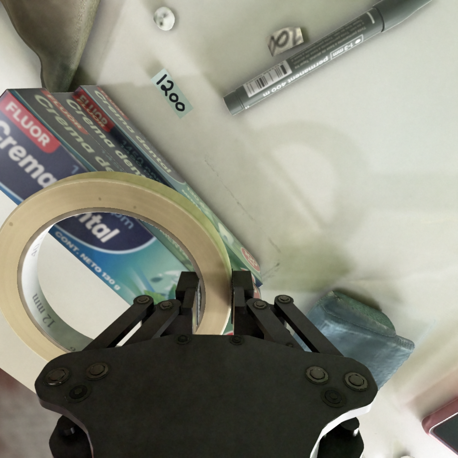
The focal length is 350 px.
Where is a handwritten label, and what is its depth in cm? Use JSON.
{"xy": [280, 43], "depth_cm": 23.0}
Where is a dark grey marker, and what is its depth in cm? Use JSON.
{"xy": [297, 68], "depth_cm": 22.5}
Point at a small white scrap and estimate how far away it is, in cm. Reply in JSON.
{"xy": [161, 15], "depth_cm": 22.2}
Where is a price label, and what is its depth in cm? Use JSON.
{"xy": [175, 96], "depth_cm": 24.5}
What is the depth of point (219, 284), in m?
0.152
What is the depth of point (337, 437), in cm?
10.2
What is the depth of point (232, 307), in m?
0.144
